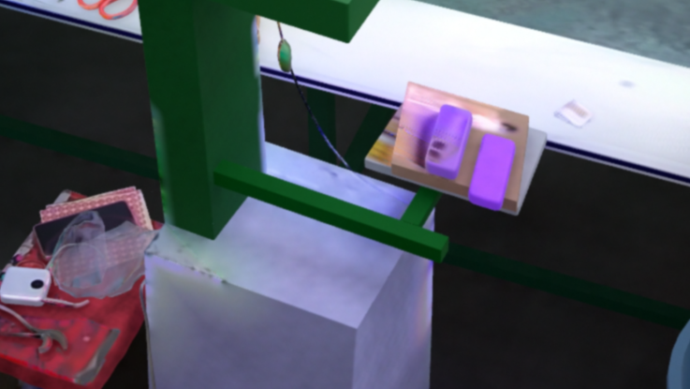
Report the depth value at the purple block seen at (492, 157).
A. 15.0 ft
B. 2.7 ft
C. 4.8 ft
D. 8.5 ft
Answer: D. 8.5 ft
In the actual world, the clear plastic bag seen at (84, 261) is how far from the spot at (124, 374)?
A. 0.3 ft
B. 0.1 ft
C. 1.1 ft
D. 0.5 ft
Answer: C. 1.1 ft
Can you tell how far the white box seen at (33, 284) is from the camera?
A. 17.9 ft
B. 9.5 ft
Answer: B. 9.5 ft
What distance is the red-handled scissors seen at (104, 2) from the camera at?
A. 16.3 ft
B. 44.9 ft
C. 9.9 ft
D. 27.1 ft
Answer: C. 9.9 ft
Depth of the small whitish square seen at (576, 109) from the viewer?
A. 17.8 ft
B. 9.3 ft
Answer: B. 9.3 ft
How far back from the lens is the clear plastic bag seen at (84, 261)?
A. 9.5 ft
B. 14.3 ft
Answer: A. 9.5 ft
